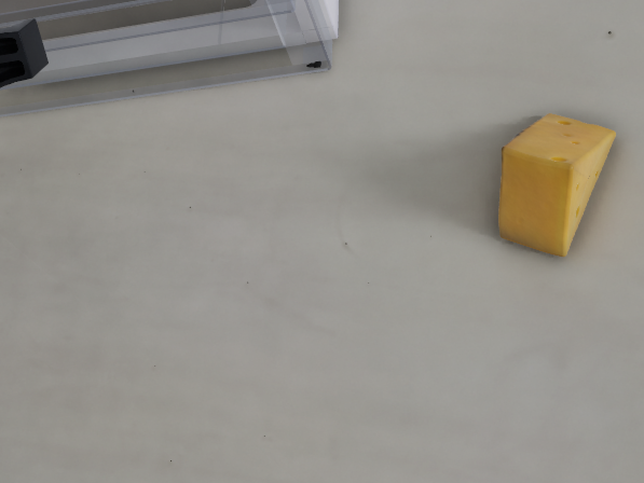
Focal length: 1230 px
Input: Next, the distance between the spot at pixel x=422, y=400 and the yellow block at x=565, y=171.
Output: 115 millimeters
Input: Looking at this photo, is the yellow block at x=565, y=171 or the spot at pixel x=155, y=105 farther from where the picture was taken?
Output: the spot at pixel x=155, y=105
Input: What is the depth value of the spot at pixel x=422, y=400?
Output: 534 millimeters
